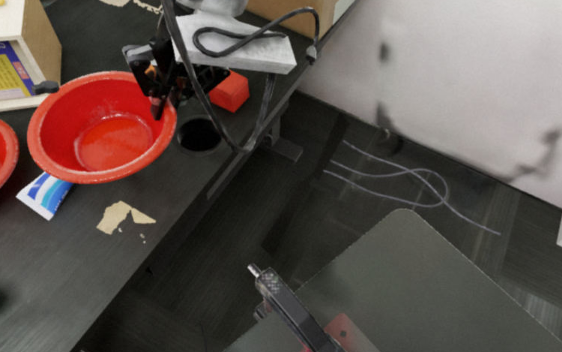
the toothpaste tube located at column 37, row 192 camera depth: 23.6 inches
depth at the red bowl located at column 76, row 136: 23.4 inches
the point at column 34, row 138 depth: 21.1 inches
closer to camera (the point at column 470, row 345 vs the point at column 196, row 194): the point at column 470, row 345
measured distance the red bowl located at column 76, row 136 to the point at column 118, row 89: 3.3 inches
